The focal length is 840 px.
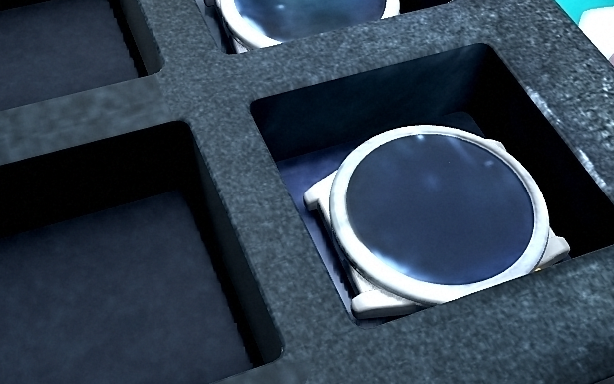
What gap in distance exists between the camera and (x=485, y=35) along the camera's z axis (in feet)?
0.70

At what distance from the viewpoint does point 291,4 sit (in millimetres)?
237

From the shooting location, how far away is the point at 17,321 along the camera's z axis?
187 millimetres

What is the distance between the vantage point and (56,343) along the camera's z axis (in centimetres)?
18.4

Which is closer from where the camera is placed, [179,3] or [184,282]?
[184,282]

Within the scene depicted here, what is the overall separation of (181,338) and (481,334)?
2.60 inches

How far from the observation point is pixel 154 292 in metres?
0.19

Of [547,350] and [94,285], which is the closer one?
[547,350]

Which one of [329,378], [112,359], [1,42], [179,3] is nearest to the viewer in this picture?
[329,378]

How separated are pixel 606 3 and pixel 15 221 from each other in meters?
0.29

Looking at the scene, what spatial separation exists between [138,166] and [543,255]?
0.10 m

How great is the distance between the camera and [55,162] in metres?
0.19

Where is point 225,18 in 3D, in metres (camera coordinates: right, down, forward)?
(-0.023, -0.048, 0.234)

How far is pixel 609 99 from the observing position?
20.2 cm

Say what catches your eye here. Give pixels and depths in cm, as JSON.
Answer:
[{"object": "watch case", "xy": [473, 196], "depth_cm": 19.8}]

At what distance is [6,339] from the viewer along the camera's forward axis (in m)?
0.18

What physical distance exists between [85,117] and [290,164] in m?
0.06

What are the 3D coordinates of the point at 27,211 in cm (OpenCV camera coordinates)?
(-6.5, 0.5, 19.6)
